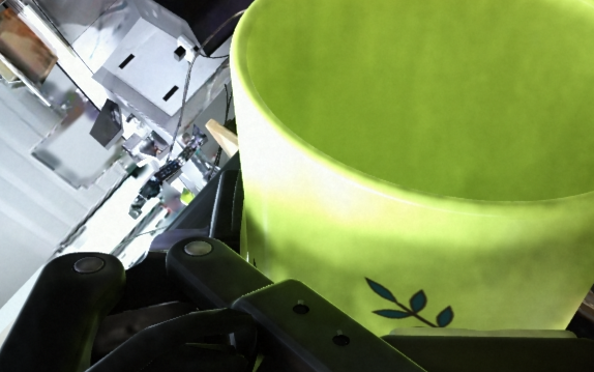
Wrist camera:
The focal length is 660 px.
> From the camera's viewpoint, is pixel (x=105, y=260) closer in than pixel (x=358, y=344)?
nope
> Tell me: pixel (x=298, y=339) or pixel (x=487, y=113), which is nearer the camera? Use a full sentence.
Looking at pixel (x=298, y=339) and pixel (x=487, y=113), the camera sits closer to pixel (x=298, y=339).
> In this picture, how far from the camera is pixel (x=307, y=239)? Use a full sentence.
The distance between the camera and pixel (x=307, y=239) comes out to 0.118 m.
> Using depth, how far is pixel (x=339, y=198) from pixel (x=84, y=299)? Use a full sentence.
Measured point to point, pixel (x=339, y=198) and pixel (x=84, y=299) are 0.044 m apart.
> What is the direct line distance between pixel (x=358, y=344) and pixel (x=307, y=239)? Use a full sentence.
The Euclidean distance from pixel (x=358, y=344) to pixel (x=307, y=239) measures 0.031 m.
